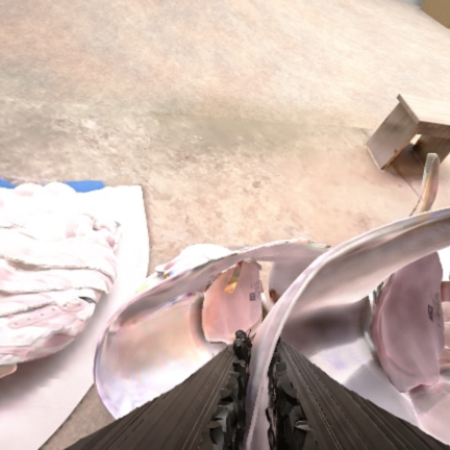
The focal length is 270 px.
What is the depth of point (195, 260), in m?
0.328
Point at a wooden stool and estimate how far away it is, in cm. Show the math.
Location: (439, 134)
Edge pixels: (379, 167), (448, 102)
Size in the image = sqrt((448 - 379)^2 + (167 - 102)^2) = 95 px
Real size: about 37.1 cm
Depth = focal length * real size / size in the image = 270 * 37.1 / 95 = 105.4 cm
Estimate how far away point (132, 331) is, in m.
0.173
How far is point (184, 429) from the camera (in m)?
0.026
